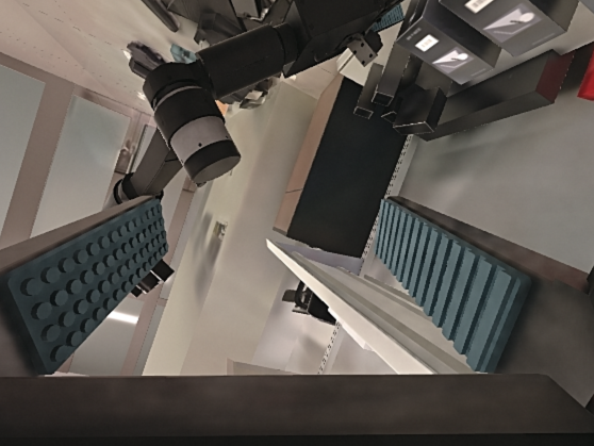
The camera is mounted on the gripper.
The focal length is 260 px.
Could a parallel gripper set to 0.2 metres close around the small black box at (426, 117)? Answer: yes
